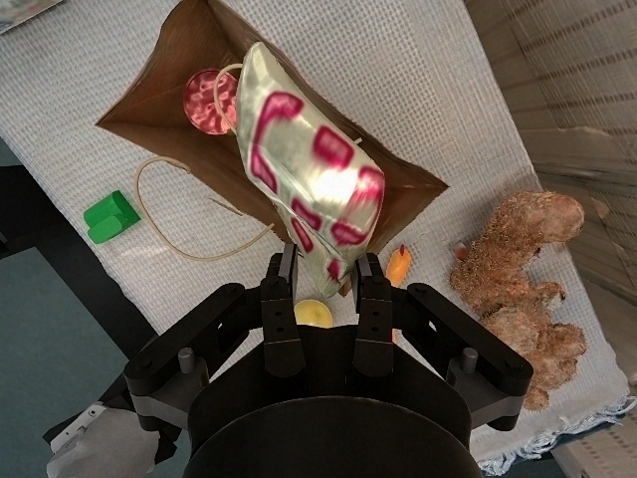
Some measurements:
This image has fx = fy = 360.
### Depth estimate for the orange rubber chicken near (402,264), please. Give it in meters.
Around 0.596 m.

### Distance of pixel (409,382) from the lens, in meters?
I'd say 0.111 m.

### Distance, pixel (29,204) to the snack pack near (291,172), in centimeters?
Best guess: 79.1 cm.

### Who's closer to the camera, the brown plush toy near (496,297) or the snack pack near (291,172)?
The snack pack is nearer the lens.

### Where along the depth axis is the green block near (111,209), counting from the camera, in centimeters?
57.8 cm.

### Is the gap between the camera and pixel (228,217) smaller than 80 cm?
yes

